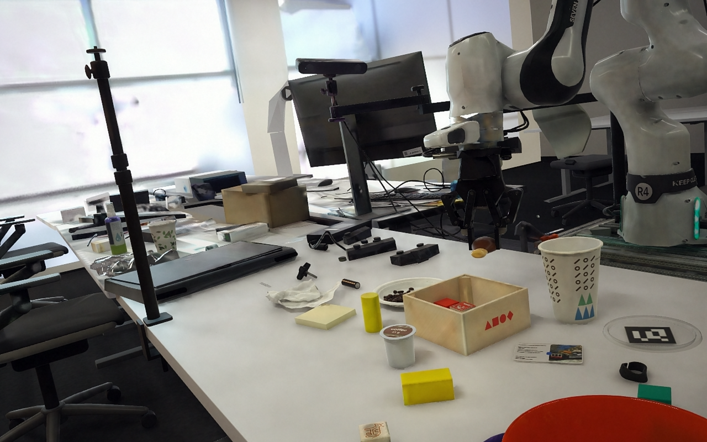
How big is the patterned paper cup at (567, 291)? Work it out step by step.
Real span ≈ 13.4 cm
Edges: (566, 323), (571, 237)
Apparent span = √((571 − 566)² + (323 − 237)²) = 86 px
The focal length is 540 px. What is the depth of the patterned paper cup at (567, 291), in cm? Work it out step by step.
Distance from the camera = focal length × real span ÷ apparent span = 540 × 13.4 ÷ 86 = 84.1 cm
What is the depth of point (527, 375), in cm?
66.4
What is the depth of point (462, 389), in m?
0.653
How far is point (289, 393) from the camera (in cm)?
70.1
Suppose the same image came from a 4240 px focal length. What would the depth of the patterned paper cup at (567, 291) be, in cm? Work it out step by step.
Distance from the camera = focal length × real span ÷ apparent span = 4240 × 13.4 ÷ 86 = 660.7 cm
